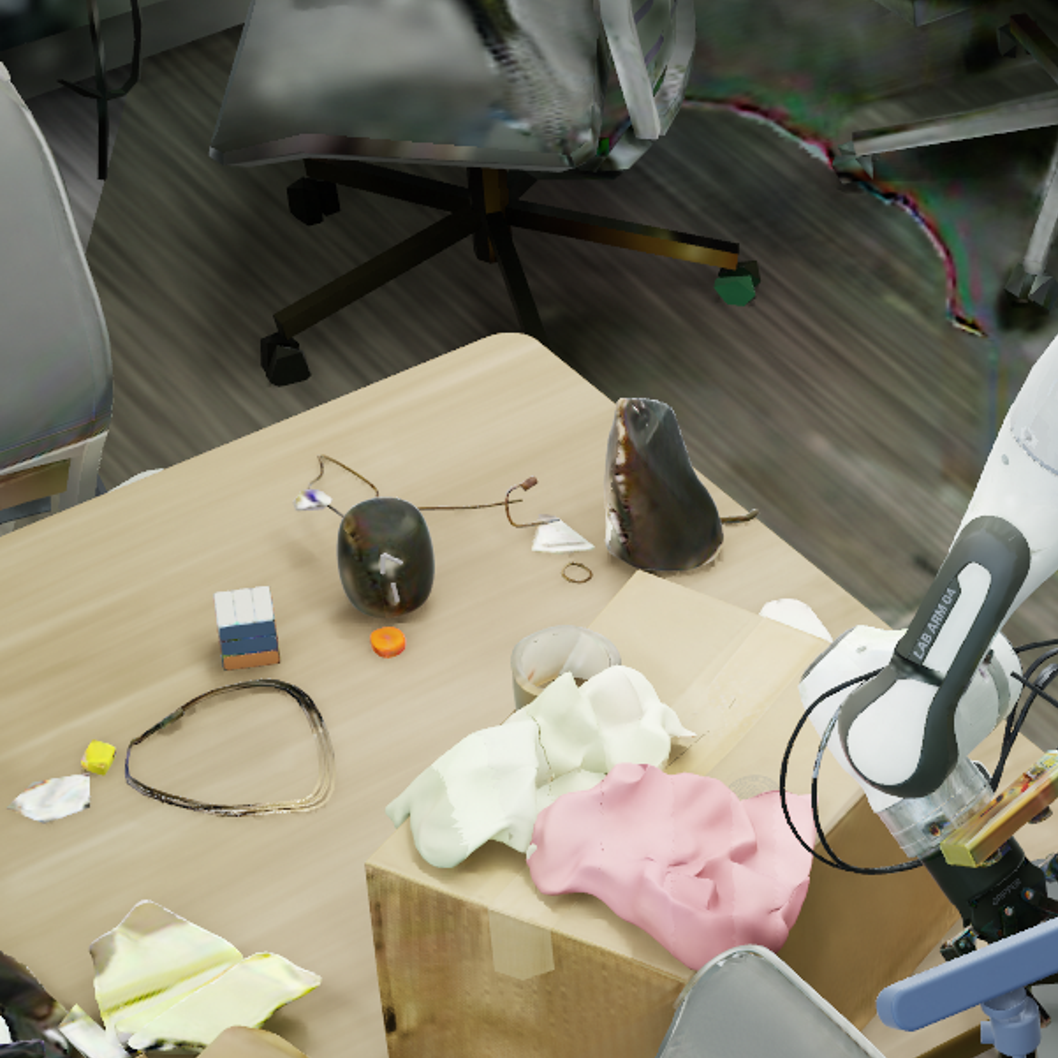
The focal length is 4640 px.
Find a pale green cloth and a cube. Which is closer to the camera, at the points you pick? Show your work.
Pale green cloth: at (634, 719), depth ≈ 403.4 cm
Cube: at (250, 634), depth ≈ 457.3 cm
Depths: 403.4 < 457.3
Closer to the camera: pale green cloth
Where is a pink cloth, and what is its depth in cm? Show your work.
Location: (609, 840)
Edge pixels: (531, 838), (806, 894)
Apparent size = √((806 - 531)² + (894 - 838)²) = 281 px
Physical size ≈ 23.7 cm
Distance from the camera = focal length × physical size / apparent size = 4640 × 23.7 / 281 = 391.3 cm
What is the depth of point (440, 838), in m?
3.94
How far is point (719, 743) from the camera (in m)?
4.08
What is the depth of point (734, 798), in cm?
397.0
